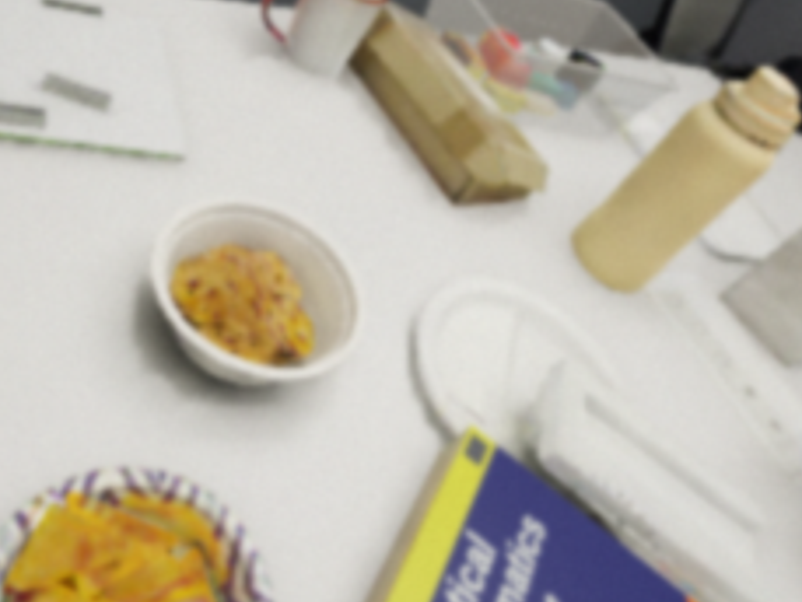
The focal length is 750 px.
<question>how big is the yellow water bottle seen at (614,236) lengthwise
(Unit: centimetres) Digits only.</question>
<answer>26.2</answer>
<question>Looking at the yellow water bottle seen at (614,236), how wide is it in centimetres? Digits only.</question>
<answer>9.3</answer>
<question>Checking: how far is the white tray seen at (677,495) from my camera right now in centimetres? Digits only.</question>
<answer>58.9</answer>
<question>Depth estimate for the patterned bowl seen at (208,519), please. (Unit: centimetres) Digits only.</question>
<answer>40.8</answer>
